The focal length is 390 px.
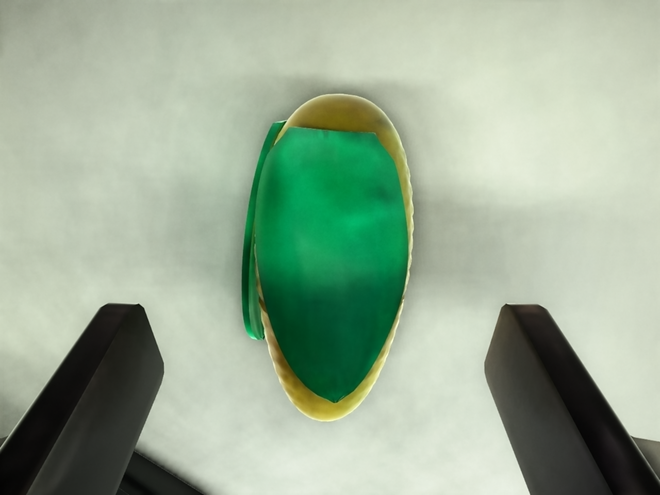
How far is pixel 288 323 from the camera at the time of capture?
8.2 cm

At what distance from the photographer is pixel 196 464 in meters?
0.151

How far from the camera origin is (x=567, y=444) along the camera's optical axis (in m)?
0.055

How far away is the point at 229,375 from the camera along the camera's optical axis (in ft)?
0.451

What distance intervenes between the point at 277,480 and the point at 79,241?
0.367 feet

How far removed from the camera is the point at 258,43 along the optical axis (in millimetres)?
106

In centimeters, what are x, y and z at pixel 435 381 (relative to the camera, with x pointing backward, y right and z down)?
(-13.0, 3.5, 4.4)

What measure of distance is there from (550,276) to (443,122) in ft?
0.183

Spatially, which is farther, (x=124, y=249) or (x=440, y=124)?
(x=124, y=249)

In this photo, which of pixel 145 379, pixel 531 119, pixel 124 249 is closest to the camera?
pixel 145 379

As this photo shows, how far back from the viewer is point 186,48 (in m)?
0.108

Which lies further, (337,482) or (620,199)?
(337,482)

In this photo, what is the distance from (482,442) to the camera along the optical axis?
135 mm

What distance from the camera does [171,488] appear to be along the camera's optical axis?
14.8 centimetres

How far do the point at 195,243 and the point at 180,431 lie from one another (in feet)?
0.246

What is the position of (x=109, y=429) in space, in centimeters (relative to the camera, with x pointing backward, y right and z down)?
(-6.4, -3.6, 3.0)

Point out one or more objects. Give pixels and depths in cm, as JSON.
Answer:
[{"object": "toy corn cob", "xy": [299, 216], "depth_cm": 7.5}]

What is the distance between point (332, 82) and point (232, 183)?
4.1 centimetres
